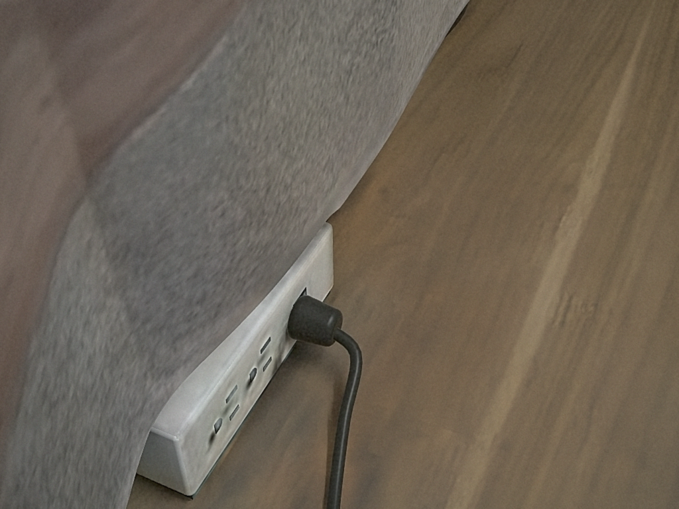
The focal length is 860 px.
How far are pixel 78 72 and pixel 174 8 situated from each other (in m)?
0.037

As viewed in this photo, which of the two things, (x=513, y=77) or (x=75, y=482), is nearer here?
(x=75, y=482)

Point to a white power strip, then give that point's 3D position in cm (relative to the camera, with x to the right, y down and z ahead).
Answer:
(191, 409), at (-5.9, 6.2, 34.3)

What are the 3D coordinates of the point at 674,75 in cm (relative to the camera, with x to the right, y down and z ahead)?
(24.0, -12.8, 61.9)

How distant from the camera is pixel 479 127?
1.867ft

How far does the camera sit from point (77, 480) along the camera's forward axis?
268 mm

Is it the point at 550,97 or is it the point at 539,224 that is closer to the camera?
the point at 539,224

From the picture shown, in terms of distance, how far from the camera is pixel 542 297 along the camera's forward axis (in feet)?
1.504

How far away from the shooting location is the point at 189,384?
352mm

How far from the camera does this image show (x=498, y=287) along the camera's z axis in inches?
18.24

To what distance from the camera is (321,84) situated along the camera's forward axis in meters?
0.370

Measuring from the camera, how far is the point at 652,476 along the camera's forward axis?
381 mm

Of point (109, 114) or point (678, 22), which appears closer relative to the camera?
point (109, 114)

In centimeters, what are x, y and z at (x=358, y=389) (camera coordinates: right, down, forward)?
(0.9, 6.4, 41.3)

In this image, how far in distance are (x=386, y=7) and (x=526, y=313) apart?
0.171 meters

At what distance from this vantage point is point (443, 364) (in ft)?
1.392

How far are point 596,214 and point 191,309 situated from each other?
0.901ft

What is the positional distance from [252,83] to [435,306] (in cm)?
19.0
